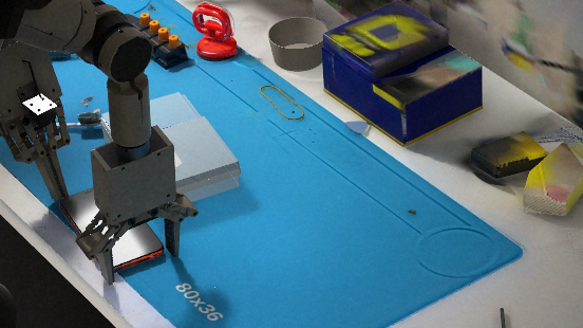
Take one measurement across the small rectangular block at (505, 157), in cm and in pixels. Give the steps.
Real size ~ 7.7 cm
Edge pixels: (477, 167), (539, 146)
Size in pixels = sqrt((539 - 477)**2 + (167 - 146)**2) = 65 px
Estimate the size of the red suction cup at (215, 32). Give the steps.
Real size ~ 7.6 cm
Edge pixels: (212, 3), (218, 61)
Size in pixels = sqrt((218 - 212)**2 + (61 - 3)**2) = 58 px
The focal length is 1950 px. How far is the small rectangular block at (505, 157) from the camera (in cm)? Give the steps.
Distance = focal length * real size / size in pixels = 1950 * 7.7 / 65 = 231.0 cm
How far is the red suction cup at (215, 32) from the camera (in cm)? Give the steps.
Distance = focal length * real size / size in pixels = 1950 * 7.6 / 58 = 255.5 cm
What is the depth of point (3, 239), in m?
3.255
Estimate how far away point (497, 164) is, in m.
2.288
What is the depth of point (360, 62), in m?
2.370
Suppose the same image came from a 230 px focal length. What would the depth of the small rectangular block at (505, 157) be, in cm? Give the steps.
Distance = focal length * real size / size in pixels = 230 * 7.7 / 65 = 27.2 cm
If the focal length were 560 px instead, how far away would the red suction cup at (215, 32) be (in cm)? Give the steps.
Distance = focal length * real size / size in pixels = 560 * 7.6 / 58 = 73.4 cm
